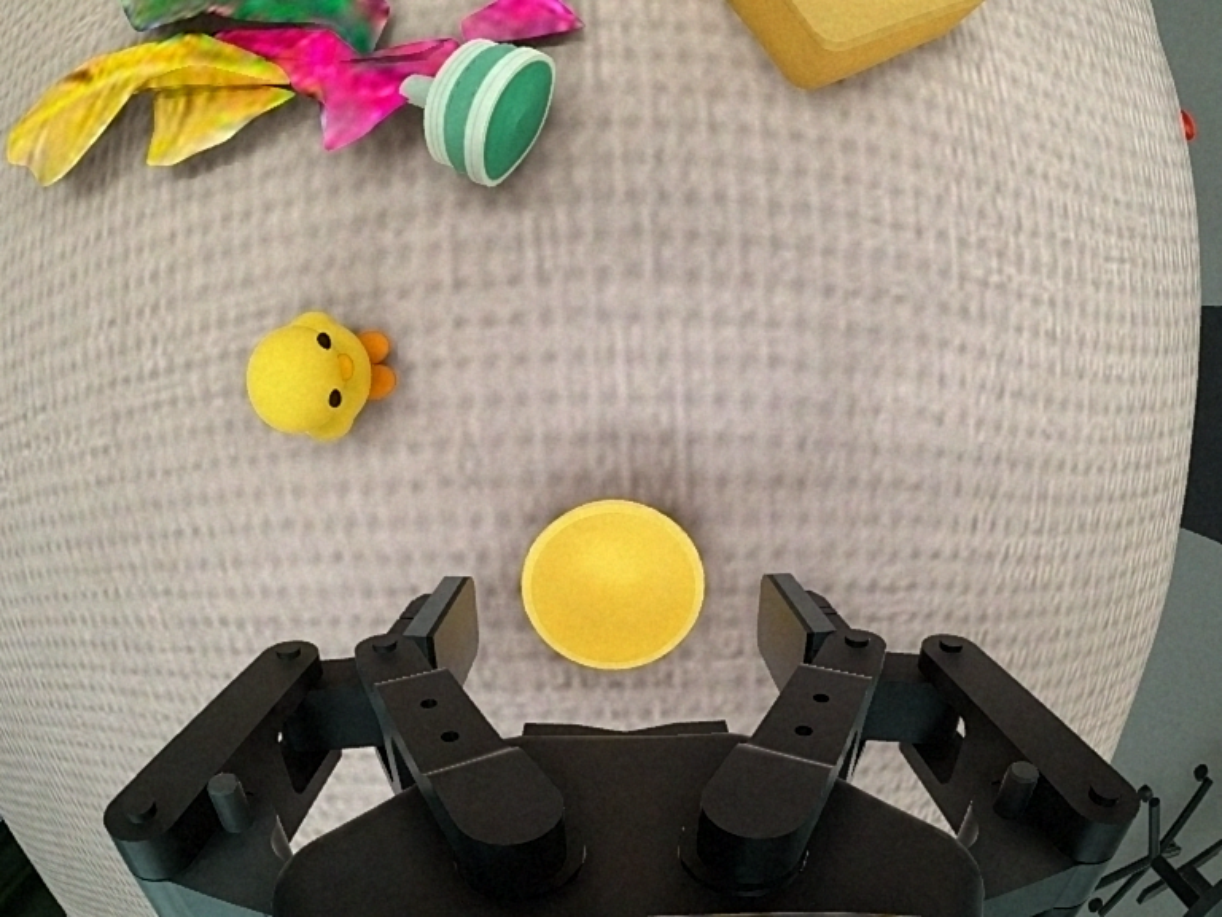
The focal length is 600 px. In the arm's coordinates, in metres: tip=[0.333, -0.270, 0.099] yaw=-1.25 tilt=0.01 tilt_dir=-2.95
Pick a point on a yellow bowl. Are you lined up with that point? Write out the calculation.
Yellow bowl: at (603, 597)
Going straight down, the gripper lands at: (617, 575)
Offset right in the picture ≈ -0.004 m
Offset up in the picture ≈ -0.007 m
Picture right, in the arm's axes = (cos(yaw), sin(yaw)) = (cos(-1.25), sin(-1.25)) = (0.315, -0.949)
Picture up, in the arm's axes = (-sin(yaw), cos(yaw)) = (0.949, 0.315)
Move = offset right × picture right + offset up × picture up = -0.004 × (0.315, -0.949) + (-0.007) × (0.949, 0.315) = (-0.008, 0.002) m
Target = tip + move = (0.333, -0.270) + (-0.008, 0.002) = (0.325, -0.268) m
Length of the move = √((-0.008)² + 0.002²) = 0.008 m
Lined up (within 0.02 m)? 0.008 < 0.02, so yes
